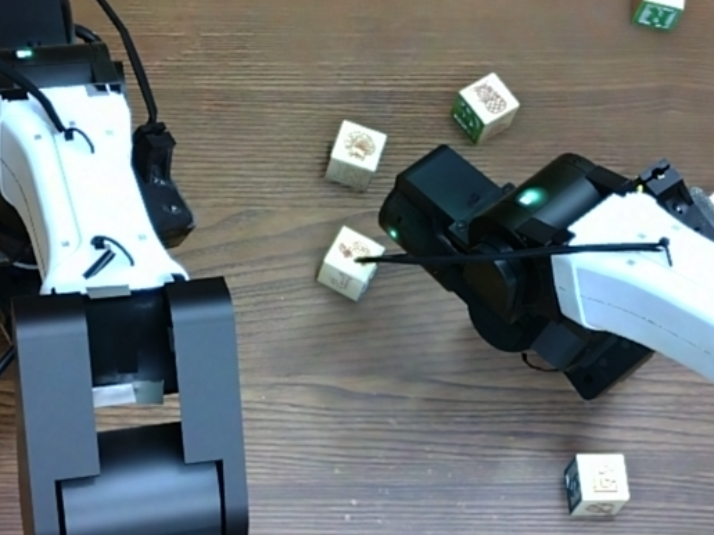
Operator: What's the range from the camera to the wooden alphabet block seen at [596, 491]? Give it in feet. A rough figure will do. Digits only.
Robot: 4
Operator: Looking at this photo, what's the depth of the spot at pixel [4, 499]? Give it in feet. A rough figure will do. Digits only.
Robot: 4
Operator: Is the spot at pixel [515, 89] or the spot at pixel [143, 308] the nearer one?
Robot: spot at pixel [143, 308]
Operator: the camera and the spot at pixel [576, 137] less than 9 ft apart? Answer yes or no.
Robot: Yes.
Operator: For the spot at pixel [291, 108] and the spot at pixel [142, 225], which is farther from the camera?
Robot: spot at pixel [291, 108]
